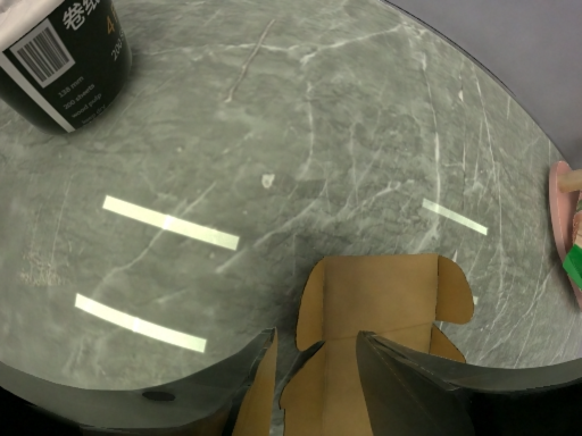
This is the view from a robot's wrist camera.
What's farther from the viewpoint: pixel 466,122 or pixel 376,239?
pixel 466,122
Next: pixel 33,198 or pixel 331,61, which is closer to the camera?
pixel 33,198
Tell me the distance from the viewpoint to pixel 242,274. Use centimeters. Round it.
17
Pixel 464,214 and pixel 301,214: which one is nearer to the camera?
pixel 301,214
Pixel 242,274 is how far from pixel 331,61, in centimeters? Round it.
19
